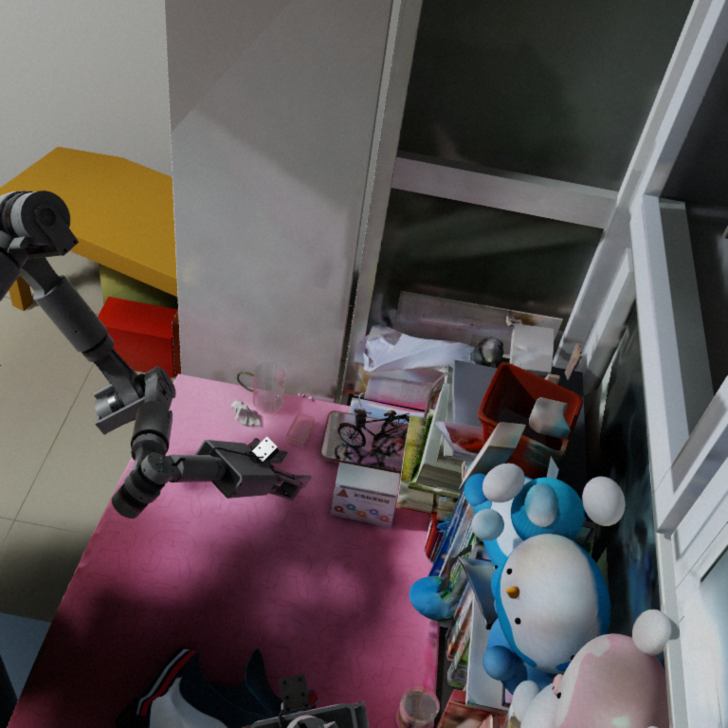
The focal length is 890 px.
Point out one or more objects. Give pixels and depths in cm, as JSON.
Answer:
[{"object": "glass mug", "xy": [265, 374], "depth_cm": 174.0}, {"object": "large soft toy", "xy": [567, 583], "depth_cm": 102.9}, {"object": "clear plastic jar", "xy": [417, 714], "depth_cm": 131.3}]

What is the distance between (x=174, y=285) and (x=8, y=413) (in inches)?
25.39

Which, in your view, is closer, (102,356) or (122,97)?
(102,356)

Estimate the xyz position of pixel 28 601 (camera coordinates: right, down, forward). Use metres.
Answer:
(-0.829, 0.588, 2.191)

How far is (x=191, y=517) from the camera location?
1558mm

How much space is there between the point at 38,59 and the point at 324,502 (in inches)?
67.85

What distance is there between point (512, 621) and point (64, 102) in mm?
2222

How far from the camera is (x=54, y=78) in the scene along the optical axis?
260.5 centimetres

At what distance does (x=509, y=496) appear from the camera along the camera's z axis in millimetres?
1104

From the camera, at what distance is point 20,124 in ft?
8.98

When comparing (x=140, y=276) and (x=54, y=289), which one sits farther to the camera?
(x=140, y=276)

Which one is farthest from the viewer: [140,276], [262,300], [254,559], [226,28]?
[140,276]

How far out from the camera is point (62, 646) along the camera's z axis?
1.37 metres

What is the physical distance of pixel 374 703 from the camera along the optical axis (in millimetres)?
1367

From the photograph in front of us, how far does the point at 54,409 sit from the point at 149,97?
96.0cm

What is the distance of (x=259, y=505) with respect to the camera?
5.220 feet

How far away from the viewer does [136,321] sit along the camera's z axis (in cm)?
265.3

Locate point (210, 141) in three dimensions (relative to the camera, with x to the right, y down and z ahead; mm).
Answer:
(-240, -349, 1389)
